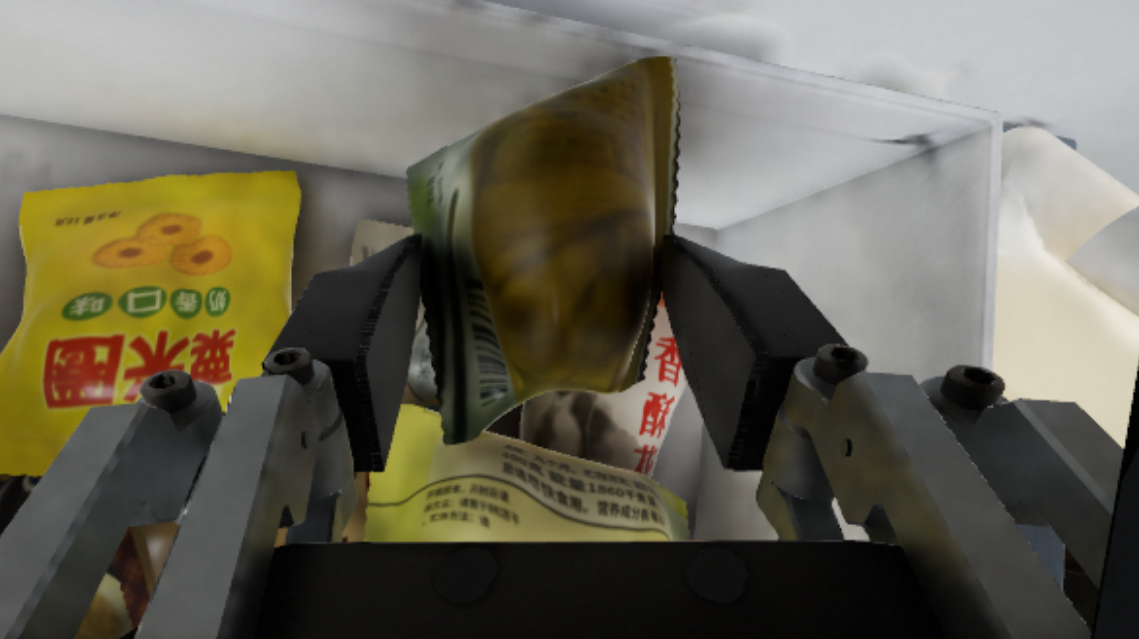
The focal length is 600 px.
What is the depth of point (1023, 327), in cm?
19.0
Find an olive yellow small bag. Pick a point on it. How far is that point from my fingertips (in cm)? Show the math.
Where the fingertips would meet: at (539, 243), depth ~ 13.4 cm
Olive yellow small bag: at (549, 239), depth ~ 9.9 cm
Forward = object depth - fingertip depth = 9.9 - 13.4 = -3.5 cm
Right of the fingertips ~ 0.0 cm
Down from the fingertips ~ 0.6 cm
Distance = sqrt(forward**2 + right**2 + down**2) = sqrt((-3.5)**2 + 0.0**2 + 0.6**2) = 3.6 cm
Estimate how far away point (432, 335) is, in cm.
12.0
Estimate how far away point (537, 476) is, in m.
0.168
